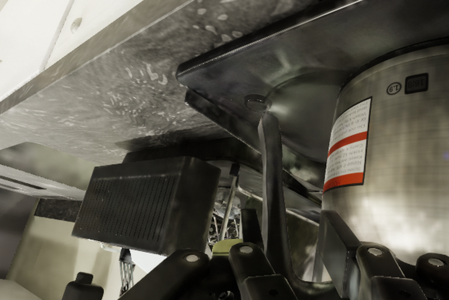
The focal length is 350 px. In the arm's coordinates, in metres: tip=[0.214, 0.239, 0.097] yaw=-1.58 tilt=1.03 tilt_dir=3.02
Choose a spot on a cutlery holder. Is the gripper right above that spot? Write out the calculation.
Cutlery holder: at (165, 194)
Spot straight below the gripper: (318, 28)
Gap right in the image ≈ -0.102 m
Gap up in the image ≈ -0.224 m
Image right, in the arm's axes = (cos(yaw), sin(yaw)) = (cos(-1.58), sin(-1.58)) = (-0.009, -1.000)
Image up, in the arm's axes = (-sin(yaw), cos(yaw)) = (1.000, -0.009)
Move = gap right × image right + gap up × image up = -0.102 × (-0.009, -1.000) + (-0.224) × (1.000, -0.009) = (-0.223, 0.104) m
Goal = tip + move = (0.214, 0.239) + (-0.223, 0.104) = (-0.009, 0.343) m
Distance to move = √((-0.223)² + 0.104²) = 0.246 m
Lined up (within 0.02 m)? 0.246 ≥ 0.02, so no
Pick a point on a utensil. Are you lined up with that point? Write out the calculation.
Utensil: at (124, 258)
Spot straight below the gripper: (318, 28)
Gap right in the image ≈ -0.156 m
Gap up in the image ≈ -0.343 m
Image right, in the arm's axes = (cos(yaw), sin(yaw)) = (cos(-1.58), sin(-1.58)) = (-0.009, -1.000)
Image up, in the arm's axes = (-sin(yaw), cos(yaw)) = (1.000, -0.009)
Move = gap right × image right + gap up × image up = -0.156 × (-0.009, -1.000) + (-0.343) × (1.000, -0.009) = (-0.342, 0.159) m
Goal = tip + move = (0.214, 0.239) + (-0.342, 0.159) = (-0.128, 0.398) m
Distance to move = √((-0.342)² + 0.159²) = 0.377 m
Lined up (within 0.02 m)? 0.377 ≥ 0.02, so no
